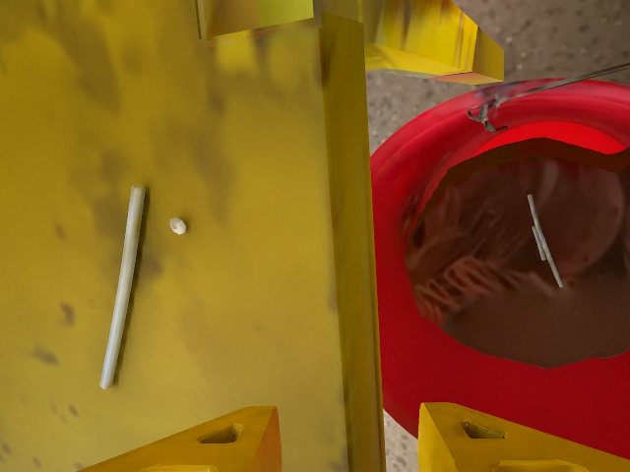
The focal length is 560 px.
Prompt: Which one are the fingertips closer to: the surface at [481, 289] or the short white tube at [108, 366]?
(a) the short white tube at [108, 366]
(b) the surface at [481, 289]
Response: a

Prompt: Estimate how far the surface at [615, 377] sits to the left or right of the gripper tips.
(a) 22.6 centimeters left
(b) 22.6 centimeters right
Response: b

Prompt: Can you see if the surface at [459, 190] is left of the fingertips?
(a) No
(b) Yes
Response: a

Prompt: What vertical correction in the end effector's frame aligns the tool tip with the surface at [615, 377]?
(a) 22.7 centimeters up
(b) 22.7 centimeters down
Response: b

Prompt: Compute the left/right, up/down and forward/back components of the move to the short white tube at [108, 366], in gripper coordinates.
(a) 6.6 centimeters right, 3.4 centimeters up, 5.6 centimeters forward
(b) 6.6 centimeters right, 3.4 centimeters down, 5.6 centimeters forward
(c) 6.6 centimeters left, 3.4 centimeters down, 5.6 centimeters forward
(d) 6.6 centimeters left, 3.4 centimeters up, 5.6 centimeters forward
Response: c

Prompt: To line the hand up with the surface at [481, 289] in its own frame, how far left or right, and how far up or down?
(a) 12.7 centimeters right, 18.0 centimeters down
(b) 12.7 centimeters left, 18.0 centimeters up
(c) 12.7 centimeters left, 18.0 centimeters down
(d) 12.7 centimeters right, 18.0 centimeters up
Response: a

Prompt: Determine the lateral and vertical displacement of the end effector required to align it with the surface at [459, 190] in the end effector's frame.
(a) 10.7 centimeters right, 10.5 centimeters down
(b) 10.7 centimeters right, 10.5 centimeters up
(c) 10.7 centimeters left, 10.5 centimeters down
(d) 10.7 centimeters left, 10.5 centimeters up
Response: a

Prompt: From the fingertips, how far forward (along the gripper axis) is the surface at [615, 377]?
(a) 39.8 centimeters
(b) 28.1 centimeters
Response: b

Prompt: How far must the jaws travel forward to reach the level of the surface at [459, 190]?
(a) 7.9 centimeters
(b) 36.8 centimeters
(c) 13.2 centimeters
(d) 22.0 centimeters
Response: b

